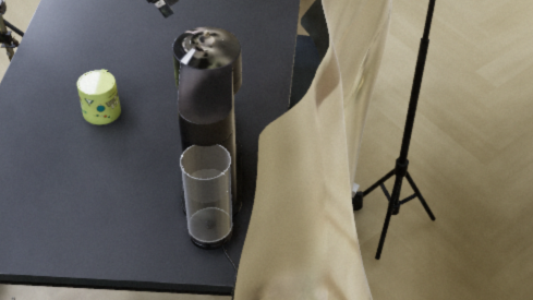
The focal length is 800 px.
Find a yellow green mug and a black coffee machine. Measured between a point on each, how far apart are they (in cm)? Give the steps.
Yellow green mug: pixel (97, 87), depth ~ 181.1 cm
Black coffee machine: pixel (201, 104), depth ~ 153.0 cm
Difference in the image plane ~ 30.3 cm
Depth difference = 181.1 - 153.0 = 28.1 cm
Total distance = sqrt(difference in the image plane**2 + depth difference**2) = sqrt(30.3**2 + 28.1**2) = 41.3 cm
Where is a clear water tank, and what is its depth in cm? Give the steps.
Pixel: (210, 203)
Edge pixels: (185, 203), (230, 198)
Apparent size = sqrt((230 - 185)**2 + (203 - 198)**2) = 45 px
Actual size ~ 8.8 cm
Distance = focal length * actual size / apparent size = 800 * 8.8 / 45 = 156.4 cm
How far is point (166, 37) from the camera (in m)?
2.102
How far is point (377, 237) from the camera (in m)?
2.636
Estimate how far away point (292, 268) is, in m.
1.369
